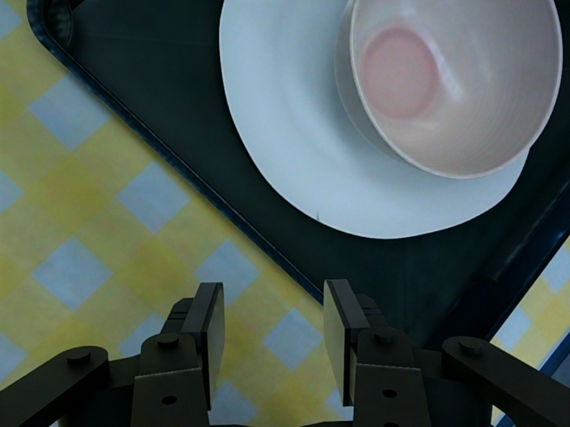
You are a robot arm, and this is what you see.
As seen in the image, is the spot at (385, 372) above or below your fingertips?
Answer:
Below
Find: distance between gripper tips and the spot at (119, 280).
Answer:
Approximately 12.1 centimeters
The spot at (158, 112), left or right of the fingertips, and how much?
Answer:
5.5 centimeters to the left
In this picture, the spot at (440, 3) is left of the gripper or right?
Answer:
Right
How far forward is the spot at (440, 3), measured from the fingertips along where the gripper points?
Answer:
Approximately 14.0 centimeters
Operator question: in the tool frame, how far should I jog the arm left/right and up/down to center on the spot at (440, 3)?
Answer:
9.3 centimeters to the right / 11.7 centimeters up
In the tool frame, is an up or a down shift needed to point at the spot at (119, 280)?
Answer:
Down
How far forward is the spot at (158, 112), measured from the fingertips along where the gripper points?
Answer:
Approximately 10.5 centimeters
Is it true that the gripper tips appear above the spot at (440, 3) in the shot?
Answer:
No
